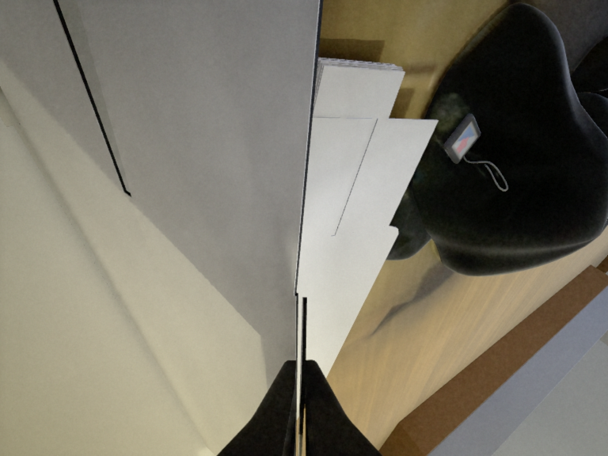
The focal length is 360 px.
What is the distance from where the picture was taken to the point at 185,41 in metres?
0.07

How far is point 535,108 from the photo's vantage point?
0.31 metres

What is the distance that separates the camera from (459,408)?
169.9 centimetres

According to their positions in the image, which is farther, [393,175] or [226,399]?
[393,175]

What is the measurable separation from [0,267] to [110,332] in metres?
0.09

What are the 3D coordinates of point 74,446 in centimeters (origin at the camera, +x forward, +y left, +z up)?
(29.6, 18.7, -17.8)

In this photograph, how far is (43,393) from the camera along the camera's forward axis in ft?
0.79

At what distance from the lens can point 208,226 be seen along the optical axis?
9.6 cm

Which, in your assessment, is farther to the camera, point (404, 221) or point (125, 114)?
point (404, 221)

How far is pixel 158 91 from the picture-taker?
0.08 m

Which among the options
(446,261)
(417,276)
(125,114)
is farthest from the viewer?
(417,276)

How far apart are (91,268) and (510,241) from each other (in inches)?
15.92

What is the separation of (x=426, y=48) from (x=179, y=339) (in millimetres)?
266

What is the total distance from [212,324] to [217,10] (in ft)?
0.36

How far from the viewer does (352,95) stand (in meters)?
0.23

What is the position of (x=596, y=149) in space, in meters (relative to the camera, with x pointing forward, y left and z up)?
(0.351, -0.282, 0.076)

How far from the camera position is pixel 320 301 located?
371 mm
